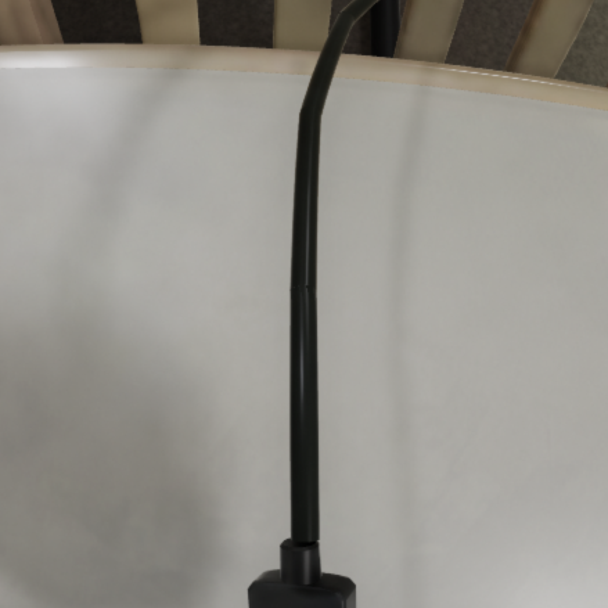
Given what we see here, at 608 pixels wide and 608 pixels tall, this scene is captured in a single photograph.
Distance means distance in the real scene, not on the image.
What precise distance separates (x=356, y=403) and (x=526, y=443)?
46 mm

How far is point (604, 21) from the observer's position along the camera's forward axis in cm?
105.2

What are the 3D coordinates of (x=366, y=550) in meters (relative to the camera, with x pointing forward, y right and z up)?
(0.160, 0.016, -0.060)

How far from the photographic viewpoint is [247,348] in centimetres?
16.6

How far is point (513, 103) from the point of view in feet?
0.59

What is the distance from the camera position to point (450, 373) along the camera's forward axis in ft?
0.55

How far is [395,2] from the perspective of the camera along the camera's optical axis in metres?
0.97

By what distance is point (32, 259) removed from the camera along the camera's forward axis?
0.542 ft

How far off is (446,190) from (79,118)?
0.10 meters

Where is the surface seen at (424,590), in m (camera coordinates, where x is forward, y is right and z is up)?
(0.159, 0.031, -0.071)

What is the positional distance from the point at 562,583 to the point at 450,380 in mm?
63

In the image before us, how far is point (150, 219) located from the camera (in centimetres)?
16.9

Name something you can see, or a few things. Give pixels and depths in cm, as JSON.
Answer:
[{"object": "black cable", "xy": [299, 489], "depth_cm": 8.5}]

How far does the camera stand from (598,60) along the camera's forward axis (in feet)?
3.40
